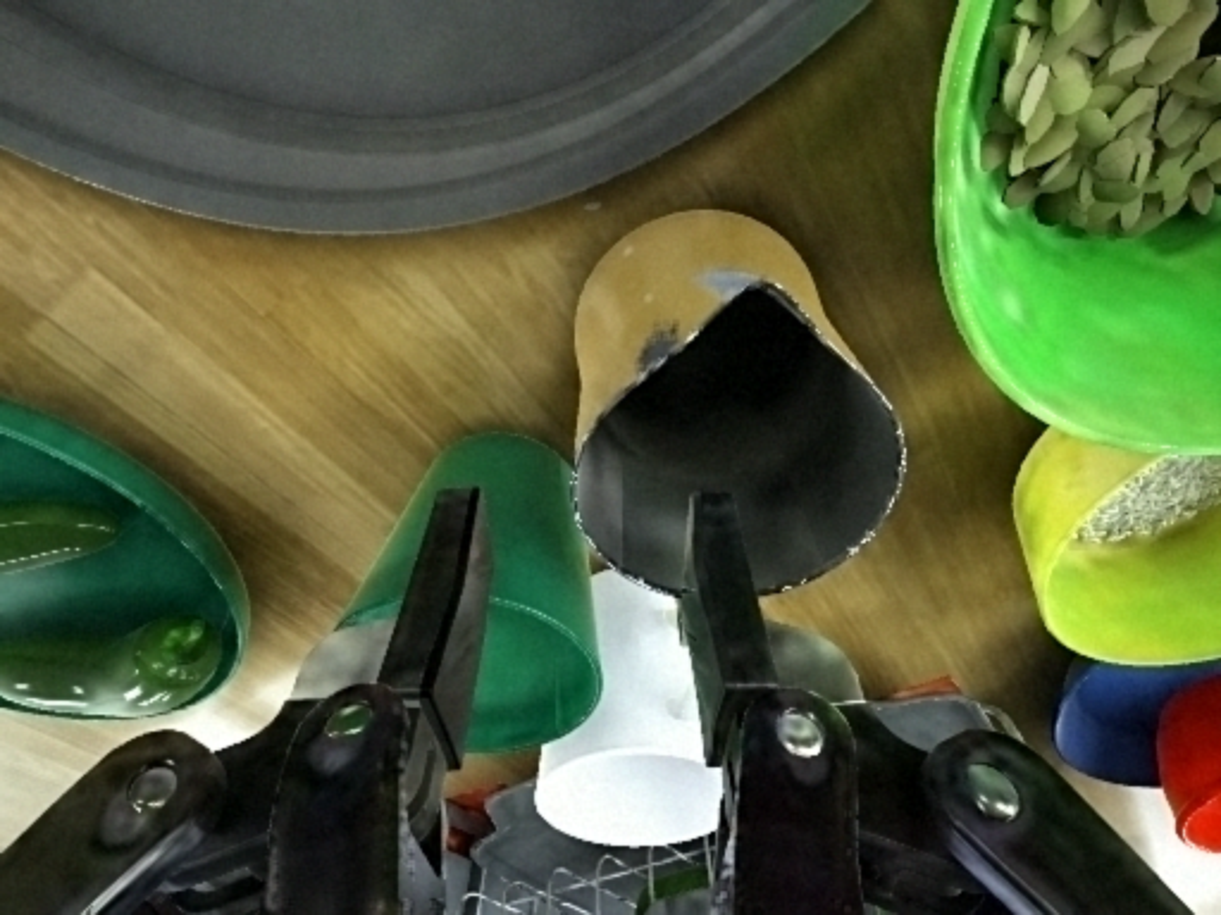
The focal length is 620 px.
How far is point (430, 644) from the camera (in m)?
0.08
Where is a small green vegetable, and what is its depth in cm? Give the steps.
Location: (67, 537)
Endpoints: (62, 498), (62, 559)
Apparent span = 559 - 498 = 61 px
True span: about 2.2 cm
Distance from the camera = focal length * true span / apparent span = 620 * 2.2 / 61 = 22.4 cm
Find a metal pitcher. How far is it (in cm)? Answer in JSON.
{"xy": [709, 382], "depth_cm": 20.5}
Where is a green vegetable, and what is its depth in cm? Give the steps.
Location: (48, 680)
Endpoints: (106, 636), (119, 717)
Apparent span = sqrt((119 - 106)^2 + (717 - 636)^2) = 82 px
True span: about 3.6 cm
Distance from the camera = focal length * true span / apparent span = 620 * 3.6 / 82 = 27.2 cm
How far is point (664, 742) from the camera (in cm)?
19.4
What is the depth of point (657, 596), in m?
0.24
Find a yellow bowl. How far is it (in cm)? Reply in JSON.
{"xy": [1179, 565], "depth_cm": 23.9}
